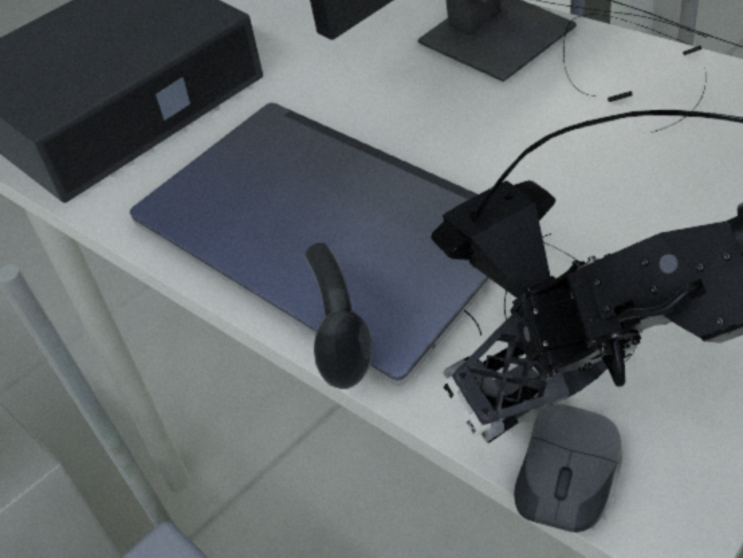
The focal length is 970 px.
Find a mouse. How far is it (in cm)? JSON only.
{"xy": [573, 444], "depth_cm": 74.2}
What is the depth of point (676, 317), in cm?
54.4
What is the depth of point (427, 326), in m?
0.858
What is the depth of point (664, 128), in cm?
105.0
